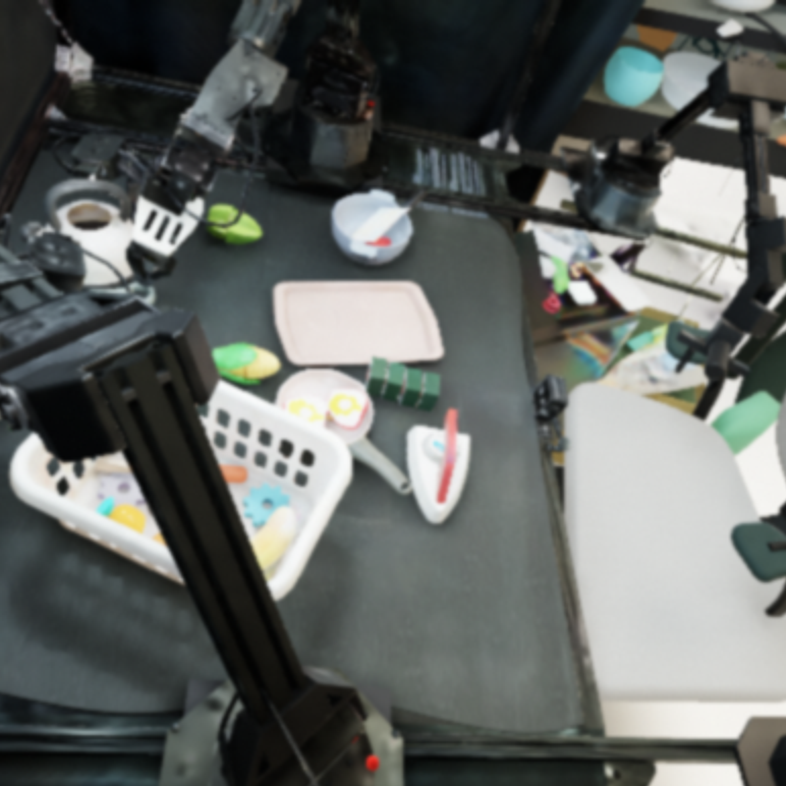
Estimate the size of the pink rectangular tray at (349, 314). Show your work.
True size ≈ 22.8 cm
Edges: (274, 322), (437, 322)
Size in pixels = 437 − 274 = 163 px
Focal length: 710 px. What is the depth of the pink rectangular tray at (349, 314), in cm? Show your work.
Distance = focal length × true size / size in pixels = 710 × 22.8 / 163 = 99.3 cm
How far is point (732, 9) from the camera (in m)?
1.426
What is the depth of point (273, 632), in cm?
45.7
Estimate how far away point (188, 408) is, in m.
0.379
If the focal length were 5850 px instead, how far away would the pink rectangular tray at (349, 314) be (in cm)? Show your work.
Distance = focal length × true size / size in pixels = 5850 × 22.8 / 163 = 818.3 cm
